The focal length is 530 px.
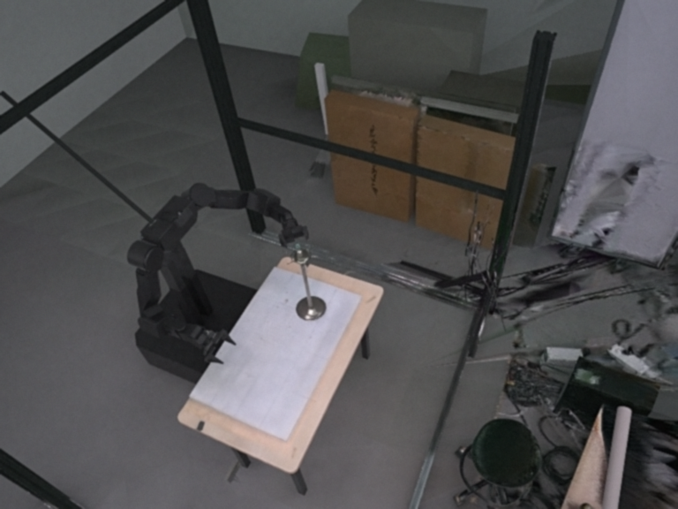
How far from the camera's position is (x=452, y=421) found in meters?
2.837

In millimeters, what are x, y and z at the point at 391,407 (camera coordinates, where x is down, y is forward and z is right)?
(841, 2918, 289)

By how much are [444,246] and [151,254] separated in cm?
203.3

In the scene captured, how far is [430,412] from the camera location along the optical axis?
9.457 feet

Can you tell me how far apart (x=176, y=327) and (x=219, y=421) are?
457 millimetres

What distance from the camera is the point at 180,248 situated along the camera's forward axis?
2.703 meters

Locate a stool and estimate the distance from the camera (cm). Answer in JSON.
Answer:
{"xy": [510, 451], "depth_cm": 229.2}

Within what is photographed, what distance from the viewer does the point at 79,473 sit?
282.3 cm

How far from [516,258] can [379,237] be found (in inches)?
36.47

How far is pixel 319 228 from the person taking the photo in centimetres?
383.4

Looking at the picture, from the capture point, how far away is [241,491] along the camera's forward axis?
269.7 centimetres

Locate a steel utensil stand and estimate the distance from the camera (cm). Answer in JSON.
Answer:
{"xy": [315, 305], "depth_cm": 262.6}

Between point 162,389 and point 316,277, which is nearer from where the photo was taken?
point 316,277

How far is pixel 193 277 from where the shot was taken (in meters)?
2.870

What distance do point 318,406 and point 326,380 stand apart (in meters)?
0.126

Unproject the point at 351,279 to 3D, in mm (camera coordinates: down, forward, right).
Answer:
(131, 2762, 67)

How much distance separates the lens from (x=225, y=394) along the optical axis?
7.773ft

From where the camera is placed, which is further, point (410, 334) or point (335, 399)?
point (410, 334)

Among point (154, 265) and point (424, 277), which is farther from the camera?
point (424, 277)
